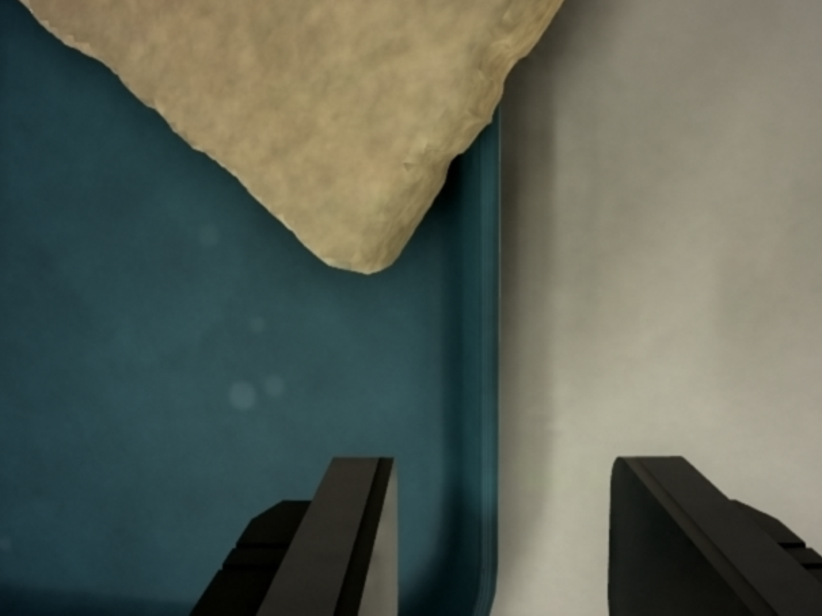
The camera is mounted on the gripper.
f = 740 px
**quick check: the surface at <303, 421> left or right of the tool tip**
left

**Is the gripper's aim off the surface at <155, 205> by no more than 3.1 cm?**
no

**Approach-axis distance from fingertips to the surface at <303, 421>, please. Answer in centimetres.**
6.3 cm

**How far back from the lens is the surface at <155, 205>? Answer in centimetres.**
14.2 cm

